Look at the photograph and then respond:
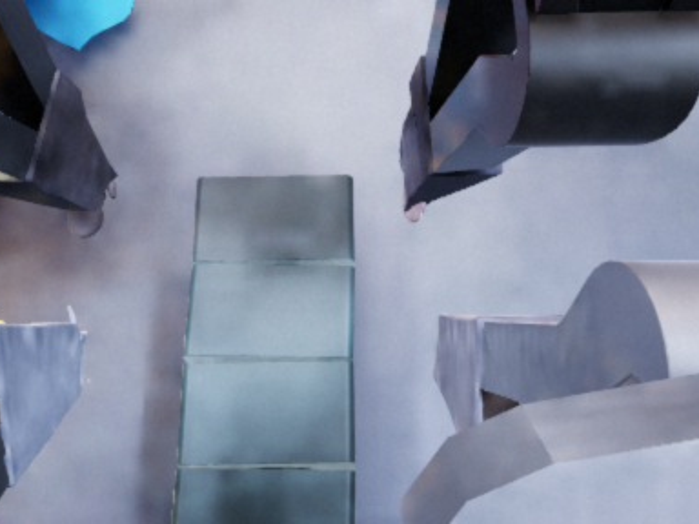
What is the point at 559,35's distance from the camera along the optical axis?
8.0cm

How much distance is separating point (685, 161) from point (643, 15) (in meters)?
0.148

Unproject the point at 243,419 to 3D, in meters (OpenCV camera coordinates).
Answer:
(-0.022, 0.033, 0.152)

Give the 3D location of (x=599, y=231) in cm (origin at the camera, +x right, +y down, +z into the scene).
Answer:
(7.0, -0.8, 20.5)

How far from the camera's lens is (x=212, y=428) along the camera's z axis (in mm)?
151

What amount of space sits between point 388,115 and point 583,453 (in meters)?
0.204

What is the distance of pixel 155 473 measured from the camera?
7.23 inches

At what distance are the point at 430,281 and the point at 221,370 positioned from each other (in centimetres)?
6.9

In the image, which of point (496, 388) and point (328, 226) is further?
point (328, 226)

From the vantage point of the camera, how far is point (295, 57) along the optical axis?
0.226 metres

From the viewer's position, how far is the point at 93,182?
150mm

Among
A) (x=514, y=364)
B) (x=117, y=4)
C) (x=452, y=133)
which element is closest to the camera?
(x=514, y=364)

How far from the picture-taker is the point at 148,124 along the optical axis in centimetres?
21.8

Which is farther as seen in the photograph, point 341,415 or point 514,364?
point 341,415

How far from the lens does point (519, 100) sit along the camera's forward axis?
8.3cm

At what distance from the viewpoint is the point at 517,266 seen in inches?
7.96
